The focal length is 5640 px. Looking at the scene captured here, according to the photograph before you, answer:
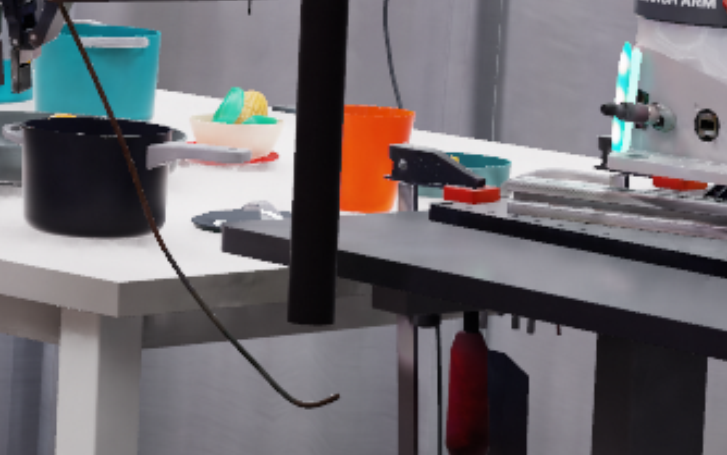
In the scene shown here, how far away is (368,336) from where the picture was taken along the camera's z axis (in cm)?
591.0

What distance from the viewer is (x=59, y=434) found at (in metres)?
4.118

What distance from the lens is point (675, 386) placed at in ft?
13.585

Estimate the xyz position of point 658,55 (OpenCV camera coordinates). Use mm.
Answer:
(211, -123, 4034)

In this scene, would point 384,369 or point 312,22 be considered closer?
point 312,22

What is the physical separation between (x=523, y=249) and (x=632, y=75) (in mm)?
158

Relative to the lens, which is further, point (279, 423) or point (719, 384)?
point (279, 423)

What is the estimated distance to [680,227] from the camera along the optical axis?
4.002 meters

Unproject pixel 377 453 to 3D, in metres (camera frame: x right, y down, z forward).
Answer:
(0.015, 0.237, 5.913)

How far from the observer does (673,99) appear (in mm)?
4027

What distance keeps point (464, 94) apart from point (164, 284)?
1772mm

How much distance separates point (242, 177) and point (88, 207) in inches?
18.12

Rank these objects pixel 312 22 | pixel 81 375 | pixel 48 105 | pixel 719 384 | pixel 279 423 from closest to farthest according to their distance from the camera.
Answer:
pixel 312 22, pixel 81 375, pixel 48 105, pixel 719 384, pixel 279 423

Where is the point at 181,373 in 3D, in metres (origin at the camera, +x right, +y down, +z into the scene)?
(-0.198, 0.159, 6.146)

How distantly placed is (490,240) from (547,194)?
61 millimetres

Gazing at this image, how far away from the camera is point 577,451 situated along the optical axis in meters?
5.683

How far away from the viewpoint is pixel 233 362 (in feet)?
19.938

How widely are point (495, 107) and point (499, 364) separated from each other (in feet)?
5.187

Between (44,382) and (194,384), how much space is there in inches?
10.47

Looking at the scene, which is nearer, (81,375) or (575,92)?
(81,375)

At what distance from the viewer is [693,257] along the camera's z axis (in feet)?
12.804

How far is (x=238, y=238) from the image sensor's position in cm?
404.5

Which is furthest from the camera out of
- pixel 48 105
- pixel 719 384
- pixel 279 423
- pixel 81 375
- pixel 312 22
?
pixel 279 423
